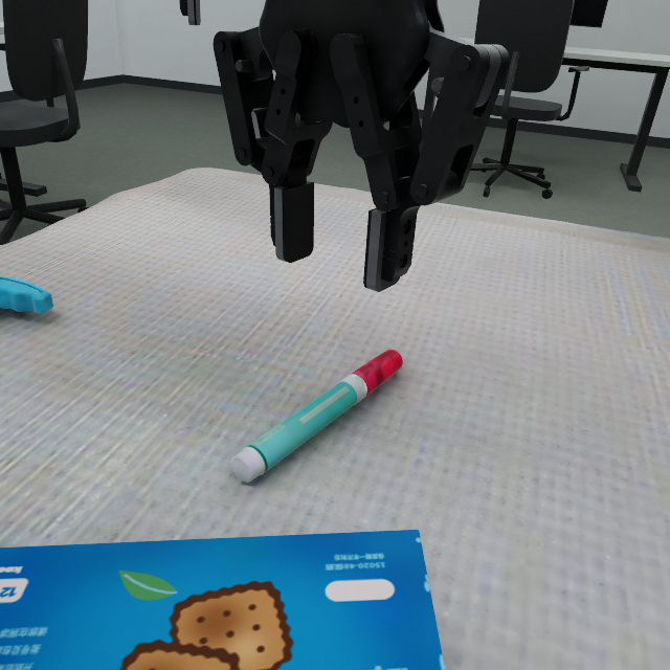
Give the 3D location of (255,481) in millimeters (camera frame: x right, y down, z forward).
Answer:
(-42, 77, 313)

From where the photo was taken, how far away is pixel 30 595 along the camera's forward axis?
0.185 m

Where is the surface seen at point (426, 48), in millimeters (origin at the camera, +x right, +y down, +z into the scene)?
(34, -106, 221)

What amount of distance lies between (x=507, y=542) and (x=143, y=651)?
0.181m

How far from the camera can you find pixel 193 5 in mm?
485

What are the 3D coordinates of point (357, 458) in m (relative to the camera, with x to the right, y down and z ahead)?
(0.013, 0.069, 0.334)

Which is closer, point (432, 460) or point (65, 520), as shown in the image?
point (65, 520)

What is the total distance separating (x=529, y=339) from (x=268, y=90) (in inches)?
11.18

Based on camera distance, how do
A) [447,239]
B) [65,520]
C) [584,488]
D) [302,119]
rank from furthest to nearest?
[447,239] > [584,488] > [65,520] > [302,119]

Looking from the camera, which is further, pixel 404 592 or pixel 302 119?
pixel 302 119

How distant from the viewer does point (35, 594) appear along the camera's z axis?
0.607 ft

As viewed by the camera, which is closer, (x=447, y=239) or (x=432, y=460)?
(x=432, y=460)

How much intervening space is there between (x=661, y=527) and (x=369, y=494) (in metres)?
0.149

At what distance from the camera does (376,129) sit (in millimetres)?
233

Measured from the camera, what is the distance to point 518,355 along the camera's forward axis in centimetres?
44.5

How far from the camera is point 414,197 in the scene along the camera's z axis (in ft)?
0.782

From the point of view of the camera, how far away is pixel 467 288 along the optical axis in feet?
1.788

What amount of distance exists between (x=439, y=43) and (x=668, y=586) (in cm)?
25.5

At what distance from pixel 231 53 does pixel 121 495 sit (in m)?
0.218

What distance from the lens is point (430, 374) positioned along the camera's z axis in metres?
0.415

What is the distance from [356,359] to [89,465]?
0.620 ft

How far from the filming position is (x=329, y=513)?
0.297 meters

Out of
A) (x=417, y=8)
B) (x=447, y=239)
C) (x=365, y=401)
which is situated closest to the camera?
(x=417, y=8)
